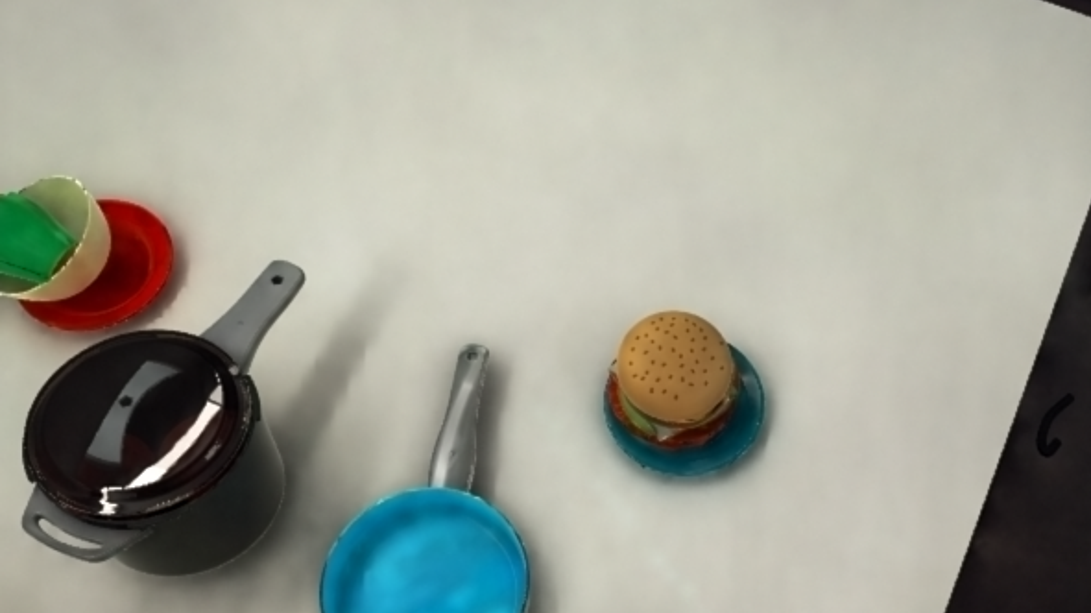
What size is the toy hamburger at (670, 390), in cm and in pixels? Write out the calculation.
Real span ≈ 8.2 cm
Endpoints: (645, 440), (706, 319)
Span in pixels = √((706 - 645)² + (440 - 319)²) = 136 px
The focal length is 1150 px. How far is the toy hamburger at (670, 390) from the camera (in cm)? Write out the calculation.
Distance = focal length · real span / span in pixels = 1150 · 8.2 / 136 = 69.3 cm
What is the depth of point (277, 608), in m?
0.651
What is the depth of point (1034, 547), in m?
1.504
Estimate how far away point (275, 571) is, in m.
0.660
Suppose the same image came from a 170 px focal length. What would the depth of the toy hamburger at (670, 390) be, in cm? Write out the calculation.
Distance = focal length · real span / span in pixels = 170 · 8.2 / 136 = 10.2 cm
